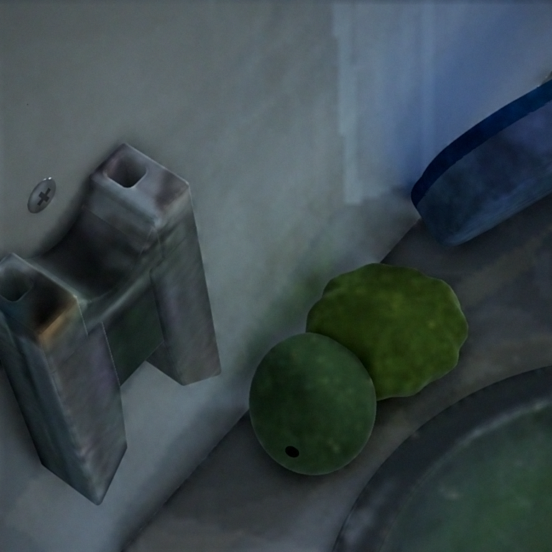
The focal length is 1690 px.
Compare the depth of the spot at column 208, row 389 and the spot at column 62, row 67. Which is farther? The spot at column 208, row 389
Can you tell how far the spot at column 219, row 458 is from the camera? 462 millimetres
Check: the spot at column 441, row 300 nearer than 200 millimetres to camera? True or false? False
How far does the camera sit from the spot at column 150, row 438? 427 millimetres
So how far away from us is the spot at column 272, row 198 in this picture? 412 millimetres
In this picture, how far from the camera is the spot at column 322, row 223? 445 millimetres
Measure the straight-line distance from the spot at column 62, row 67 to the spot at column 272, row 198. 112 millimetres
